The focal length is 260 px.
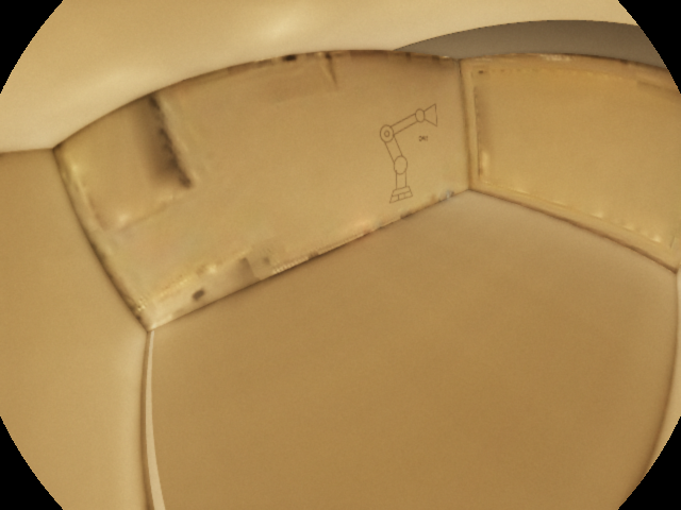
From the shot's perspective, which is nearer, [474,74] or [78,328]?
[78,328]

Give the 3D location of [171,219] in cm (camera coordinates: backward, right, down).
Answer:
(-30.3, -23.1, -4.9)

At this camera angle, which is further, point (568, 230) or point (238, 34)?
point (568, 230)

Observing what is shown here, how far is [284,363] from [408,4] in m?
0.388

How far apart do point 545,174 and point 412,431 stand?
50.6cm

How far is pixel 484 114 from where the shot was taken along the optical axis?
44.4cm

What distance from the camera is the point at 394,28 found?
0.228 m

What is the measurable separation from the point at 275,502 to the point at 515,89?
2.244 feet

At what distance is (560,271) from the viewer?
27.9cm

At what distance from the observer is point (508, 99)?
378mm

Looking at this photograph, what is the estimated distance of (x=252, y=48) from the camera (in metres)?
0.217

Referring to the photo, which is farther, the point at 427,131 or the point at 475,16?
the point at 427,131

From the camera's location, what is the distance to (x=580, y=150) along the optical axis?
294 mm

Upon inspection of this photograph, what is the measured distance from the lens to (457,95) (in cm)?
45.8

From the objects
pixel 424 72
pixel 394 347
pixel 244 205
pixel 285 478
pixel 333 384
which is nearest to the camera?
pixel 285 478

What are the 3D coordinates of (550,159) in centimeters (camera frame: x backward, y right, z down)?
(-36.0, 40.3, -18.3)

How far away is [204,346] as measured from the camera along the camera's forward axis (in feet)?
0.977

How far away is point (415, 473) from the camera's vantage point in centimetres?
14.2

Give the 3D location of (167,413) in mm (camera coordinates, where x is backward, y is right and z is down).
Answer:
(-209, -196, 180)

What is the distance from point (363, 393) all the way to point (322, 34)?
15.28 inches

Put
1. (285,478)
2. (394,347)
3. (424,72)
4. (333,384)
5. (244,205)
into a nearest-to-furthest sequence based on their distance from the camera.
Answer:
1. (285,478)
2. (333,384)
3. (394,347)
4. (244,205)
5. (424,72)

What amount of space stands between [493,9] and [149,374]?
1.942 feet

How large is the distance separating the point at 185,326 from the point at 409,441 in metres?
0.341
